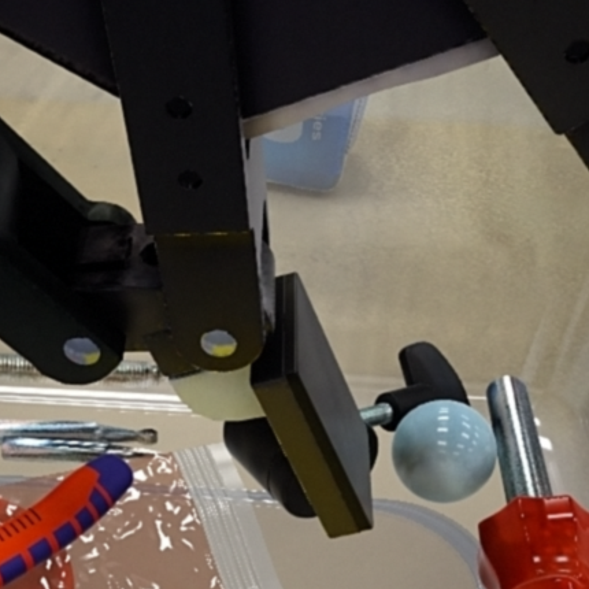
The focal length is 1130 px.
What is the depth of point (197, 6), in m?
0.109
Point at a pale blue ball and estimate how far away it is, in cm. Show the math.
Location: (432, 458)
Edge pixels: (390, 452), (497, 452)
Size in pixels = 497 - 390 = 107 px
Real size: about 2.5 cm
Depth = focal length * real size / size in pixels = 1130 * 2.5 / 107 = 26.4 cm
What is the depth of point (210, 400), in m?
0.161
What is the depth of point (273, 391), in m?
0.153
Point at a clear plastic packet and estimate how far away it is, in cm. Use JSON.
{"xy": [191, 559], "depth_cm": 25.0}
